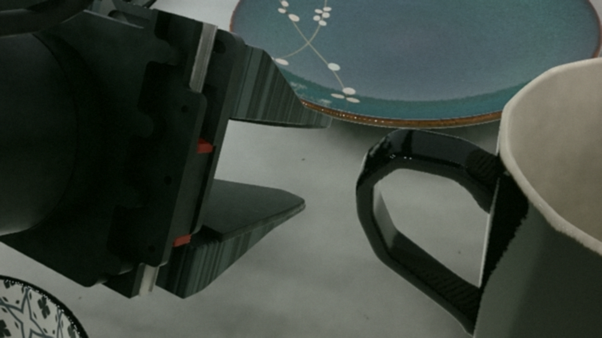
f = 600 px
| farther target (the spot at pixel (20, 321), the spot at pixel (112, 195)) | The spot at pixel (20, 321). |
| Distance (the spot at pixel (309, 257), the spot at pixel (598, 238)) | 11.7 centimetres. |
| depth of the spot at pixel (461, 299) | 20.2 centimetres. |
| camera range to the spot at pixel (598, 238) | 21.7 centimetres. |
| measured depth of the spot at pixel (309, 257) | 27.0 centimetres. |
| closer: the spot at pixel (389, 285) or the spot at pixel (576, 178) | The spot at pixel (576, 178). |
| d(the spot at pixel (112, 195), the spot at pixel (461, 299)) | 11.7 centimetres. |
